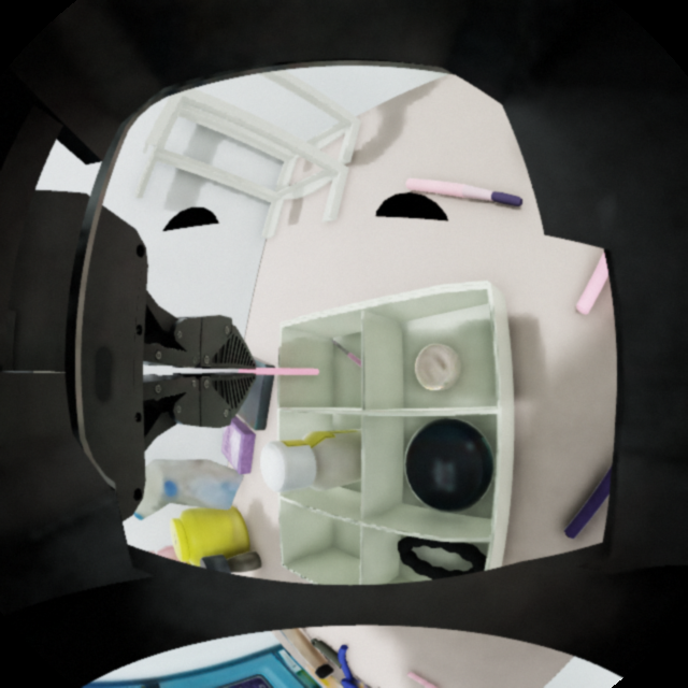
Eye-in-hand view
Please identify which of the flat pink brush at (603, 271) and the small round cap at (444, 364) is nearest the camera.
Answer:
The flat pink brush is closer to the camera.
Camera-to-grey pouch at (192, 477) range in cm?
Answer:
I'd estimate 37.3cm.
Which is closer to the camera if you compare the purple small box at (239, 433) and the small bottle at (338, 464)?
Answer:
The nearer one is the small bottle.
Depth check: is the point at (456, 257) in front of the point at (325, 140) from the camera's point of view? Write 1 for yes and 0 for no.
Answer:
1
